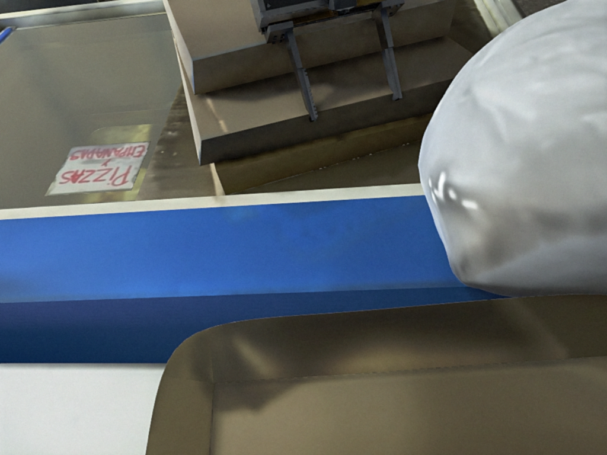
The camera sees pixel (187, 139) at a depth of sixty-three centimetres.
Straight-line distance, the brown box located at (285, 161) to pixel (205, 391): twenty-eight centimetres.
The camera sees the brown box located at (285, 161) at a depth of fifty-three centimetres.
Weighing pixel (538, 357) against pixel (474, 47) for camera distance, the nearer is pixel (538, 357).
